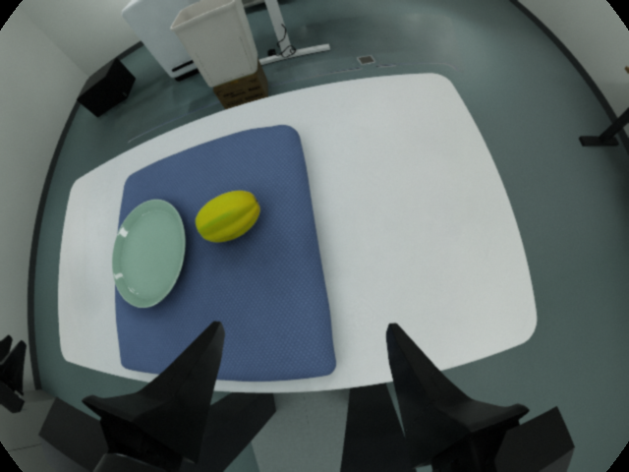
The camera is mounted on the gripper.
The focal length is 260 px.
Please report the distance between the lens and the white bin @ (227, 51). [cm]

106.1 cm

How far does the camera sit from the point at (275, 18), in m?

1.227 m

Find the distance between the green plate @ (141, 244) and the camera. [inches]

16.5 in

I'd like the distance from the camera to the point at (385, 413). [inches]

23.1 in

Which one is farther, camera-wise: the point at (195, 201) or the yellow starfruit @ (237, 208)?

The point at (195, 201)

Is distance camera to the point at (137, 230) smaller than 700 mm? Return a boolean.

True

